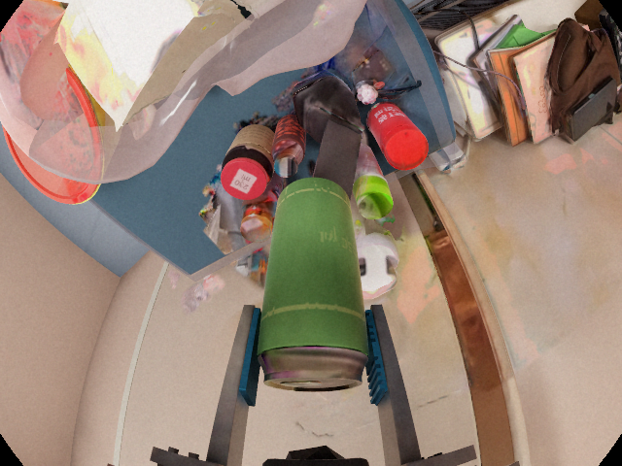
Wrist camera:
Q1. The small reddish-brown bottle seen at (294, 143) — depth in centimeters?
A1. 24.3 centimetres

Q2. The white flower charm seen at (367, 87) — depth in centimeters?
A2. 25.1 centimetres

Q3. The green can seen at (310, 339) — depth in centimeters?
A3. 9.4 centimetres

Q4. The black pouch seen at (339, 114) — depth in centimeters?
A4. 24.6 centimetres

